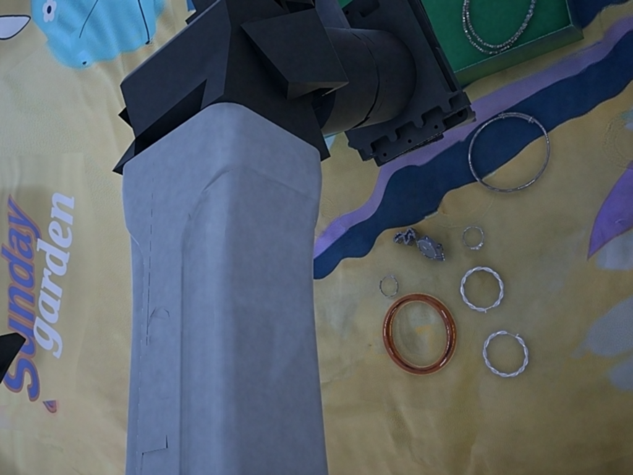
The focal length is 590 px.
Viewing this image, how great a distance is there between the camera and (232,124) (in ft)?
0.646

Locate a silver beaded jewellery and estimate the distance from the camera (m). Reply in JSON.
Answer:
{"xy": [529, 16], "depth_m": 0.491}

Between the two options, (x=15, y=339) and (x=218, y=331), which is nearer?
(x=218, y=331)

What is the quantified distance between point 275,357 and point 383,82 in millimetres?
190

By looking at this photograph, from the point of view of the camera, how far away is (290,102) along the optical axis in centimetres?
23.1

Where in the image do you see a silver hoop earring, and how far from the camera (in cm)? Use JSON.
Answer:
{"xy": [505, 375], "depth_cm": 49.8}

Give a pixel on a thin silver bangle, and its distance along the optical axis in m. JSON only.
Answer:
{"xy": [532, 120], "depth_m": 0.489}

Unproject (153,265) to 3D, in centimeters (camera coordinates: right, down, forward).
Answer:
(-5.4, 0.9, 19.7)

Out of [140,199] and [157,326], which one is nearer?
[157,326]

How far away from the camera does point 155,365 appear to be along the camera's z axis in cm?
18.1

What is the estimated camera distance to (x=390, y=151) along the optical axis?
15.38 inches

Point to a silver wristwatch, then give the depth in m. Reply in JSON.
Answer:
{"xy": [436, 252], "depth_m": 0.522}

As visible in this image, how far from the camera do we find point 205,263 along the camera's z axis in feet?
0.600

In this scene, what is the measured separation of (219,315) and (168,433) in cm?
3.6

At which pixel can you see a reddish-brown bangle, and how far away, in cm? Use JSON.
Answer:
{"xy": [423, 299], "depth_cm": 53.5}

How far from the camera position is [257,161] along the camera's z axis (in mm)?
201

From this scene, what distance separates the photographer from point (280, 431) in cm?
17.8

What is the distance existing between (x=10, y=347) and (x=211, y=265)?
463 mm

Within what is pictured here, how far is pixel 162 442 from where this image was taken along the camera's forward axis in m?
0.169

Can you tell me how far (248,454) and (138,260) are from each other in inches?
3.17

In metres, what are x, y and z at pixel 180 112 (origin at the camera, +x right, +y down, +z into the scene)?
(-0.052, -0.047, 0.223)

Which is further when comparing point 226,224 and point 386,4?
point 386,4
